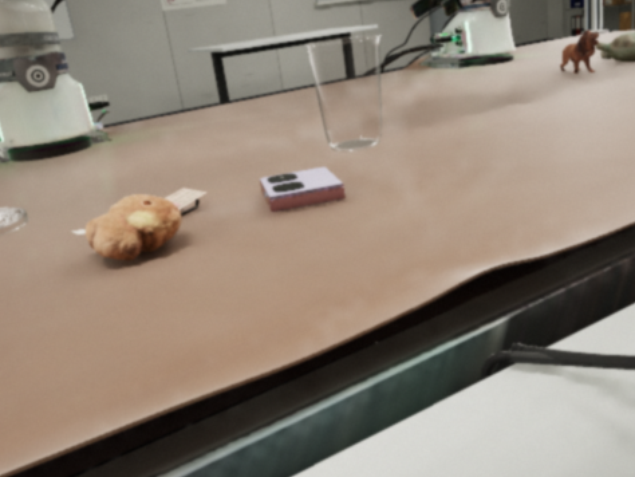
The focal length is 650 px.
**nearer the camera? the plush keychain at [152, 223] or the point at [575, 314]
A. the plush keychain at [152, 223]
B. the point at [575, 314]**
B

**camera to the clear cup at [348, 118] distance pls
A. 315.9 cm
B. 201.6 cm
C. 82.0 cm
D. 128.6 cm**
C

**Checking: how far is the green plush toy at [622, 48] from the point at [575, 314]?
A. 25.1 cm
B. 52.0 cm
C. 12.1 cm
D. 107.7 cm**
D

**Tell me: the point at [189, 257] or the green plush toy at [622, 48], which is nearer the camera?
A. the point at [189, 257]
B. the green plush toy at [622, 48]**
A

**Can you estimate how far the clear cup at [348, 118] is from the plush keychain at [152, 223]?
A. 35.3 cm
B. 71.4 cm**
A

